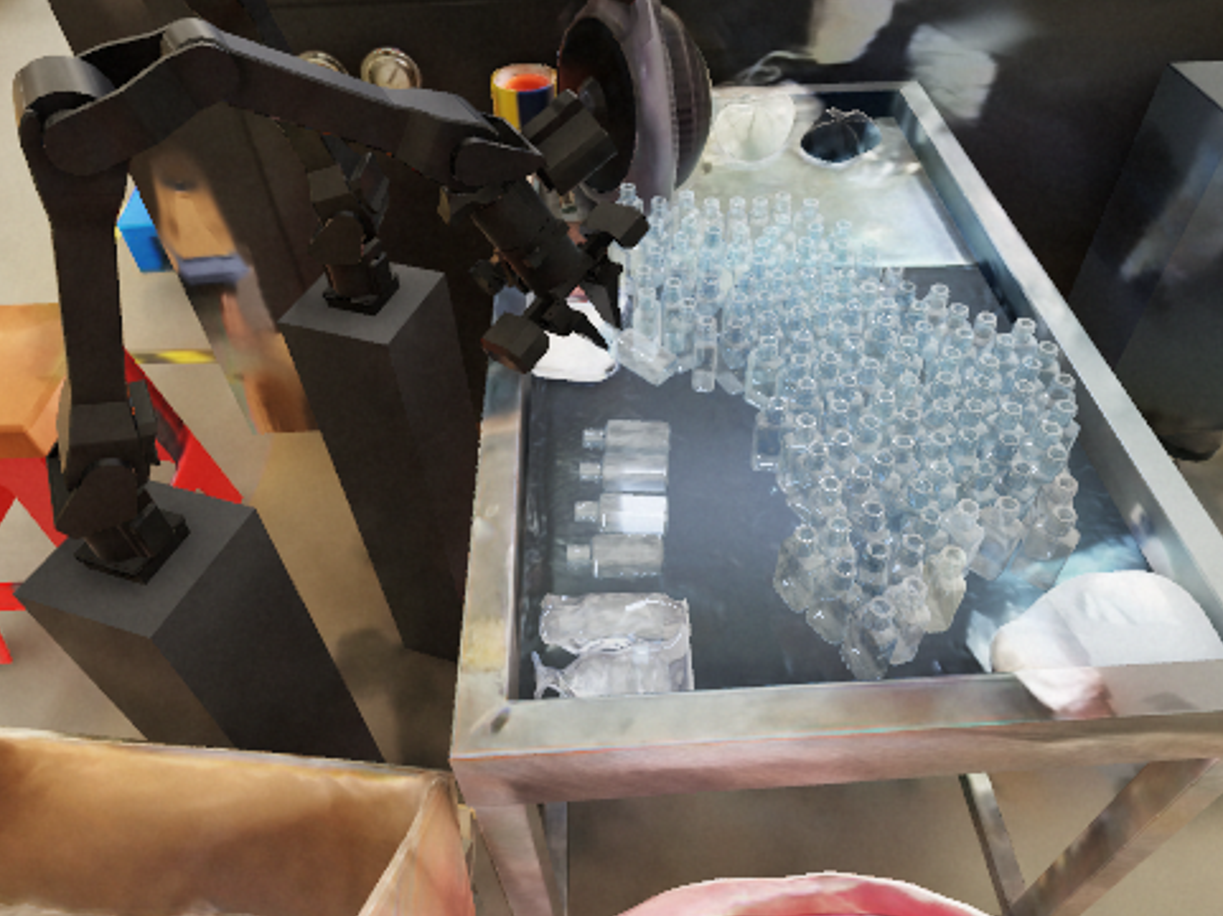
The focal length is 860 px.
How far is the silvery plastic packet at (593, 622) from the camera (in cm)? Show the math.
Real size ≈ 11.6 cm
Opposite edges: (539, 626), (688, 617)
Size in pixels = √((688 − 539)² + (626 − 617)²) = 149 px
Depth = focal length × real size ÷ size in pixels = 860 × 11.6 ÷ 149 = 67.0 cm
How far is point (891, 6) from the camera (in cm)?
122.3
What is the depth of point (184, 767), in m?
0.744
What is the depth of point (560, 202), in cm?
112.7
